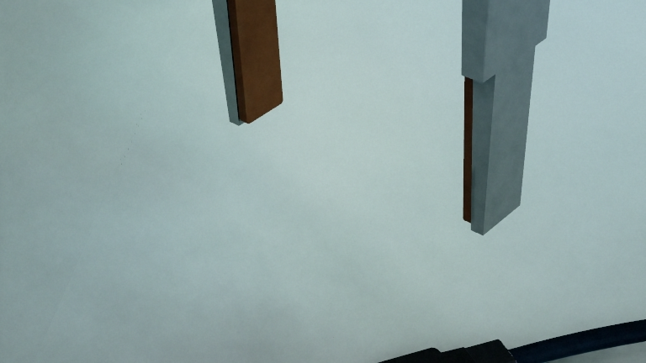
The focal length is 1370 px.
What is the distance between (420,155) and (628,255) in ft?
0.26

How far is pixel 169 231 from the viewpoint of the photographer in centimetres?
40.9

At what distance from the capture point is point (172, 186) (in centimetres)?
42.8

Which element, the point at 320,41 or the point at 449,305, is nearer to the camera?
the point at 449,305

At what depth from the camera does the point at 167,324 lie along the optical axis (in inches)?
14.70

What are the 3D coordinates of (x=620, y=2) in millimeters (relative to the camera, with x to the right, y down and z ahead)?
(116, -70, 536)

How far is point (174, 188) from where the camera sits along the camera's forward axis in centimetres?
42.8

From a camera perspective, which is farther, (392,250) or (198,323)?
(392,250)

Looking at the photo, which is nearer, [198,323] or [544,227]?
[198,323]

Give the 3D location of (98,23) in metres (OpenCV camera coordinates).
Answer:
(-0.085, -0.059, 0.518)

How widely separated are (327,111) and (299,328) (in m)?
0.11

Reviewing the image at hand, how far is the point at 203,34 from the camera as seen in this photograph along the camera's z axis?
0.51m

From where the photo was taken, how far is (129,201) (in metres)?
0.42

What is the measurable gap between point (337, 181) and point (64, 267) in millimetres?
91

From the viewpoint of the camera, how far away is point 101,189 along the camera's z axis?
1.401ft

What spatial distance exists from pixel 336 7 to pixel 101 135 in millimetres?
122

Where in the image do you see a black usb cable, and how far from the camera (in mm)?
(622, 330), 358 mm

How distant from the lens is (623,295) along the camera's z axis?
38.5 centimetres
